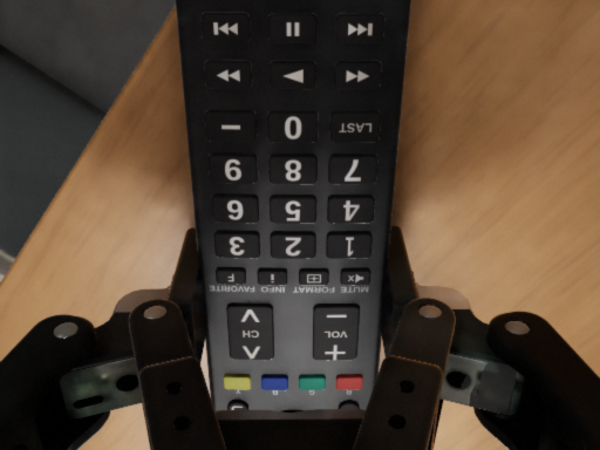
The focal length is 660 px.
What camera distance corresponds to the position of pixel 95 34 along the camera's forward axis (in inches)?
15.72

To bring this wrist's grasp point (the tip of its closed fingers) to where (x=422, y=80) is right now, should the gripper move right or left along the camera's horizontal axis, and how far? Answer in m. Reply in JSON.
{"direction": "right", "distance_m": 0.033}

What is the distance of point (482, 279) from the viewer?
202 millimetres

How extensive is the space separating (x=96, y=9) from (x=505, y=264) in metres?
0.30

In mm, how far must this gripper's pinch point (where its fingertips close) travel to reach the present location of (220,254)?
35

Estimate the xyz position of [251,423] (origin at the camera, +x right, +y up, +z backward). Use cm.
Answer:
(-0.9, -3.7, -12.4)

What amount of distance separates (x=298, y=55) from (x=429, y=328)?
0.07m

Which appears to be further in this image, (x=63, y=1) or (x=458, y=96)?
(x=63, y=1)

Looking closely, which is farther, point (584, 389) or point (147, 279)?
point (147, 279)

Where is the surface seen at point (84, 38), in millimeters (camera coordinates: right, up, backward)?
(-130, 113, -400)

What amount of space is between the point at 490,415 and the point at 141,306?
0.08 metres

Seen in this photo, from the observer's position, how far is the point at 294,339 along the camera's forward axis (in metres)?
0.18

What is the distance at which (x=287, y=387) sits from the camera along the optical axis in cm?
19.0

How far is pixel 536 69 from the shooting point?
16.9 centimetres

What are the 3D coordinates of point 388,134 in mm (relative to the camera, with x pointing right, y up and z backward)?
(20, 21, -151)

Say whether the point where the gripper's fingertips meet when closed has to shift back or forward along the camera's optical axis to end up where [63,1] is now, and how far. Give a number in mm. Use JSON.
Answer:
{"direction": "forward", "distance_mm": 193}

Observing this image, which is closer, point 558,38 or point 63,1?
point 558,38

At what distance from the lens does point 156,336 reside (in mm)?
142

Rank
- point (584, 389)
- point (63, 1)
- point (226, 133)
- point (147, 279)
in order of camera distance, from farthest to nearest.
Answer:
point (63, 1), point (147, 279), point (226, 133), point (584, 389)

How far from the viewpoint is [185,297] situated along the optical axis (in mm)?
159

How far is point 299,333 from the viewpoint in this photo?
18.1cm

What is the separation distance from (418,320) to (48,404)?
0.286 ft

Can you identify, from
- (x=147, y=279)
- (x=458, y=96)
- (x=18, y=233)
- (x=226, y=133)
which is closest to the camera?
(x=226, y=133)

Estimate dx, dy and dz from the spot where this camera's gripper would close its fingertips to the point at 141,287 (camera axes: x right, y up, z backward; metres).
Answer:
(-0.047, -0.012, -0.007)

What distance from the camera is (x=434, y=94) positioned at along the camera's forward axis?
172 millimetres

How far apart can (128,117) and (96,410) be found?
0.07 meters

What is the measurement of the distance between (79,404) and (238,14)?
0.09 metres
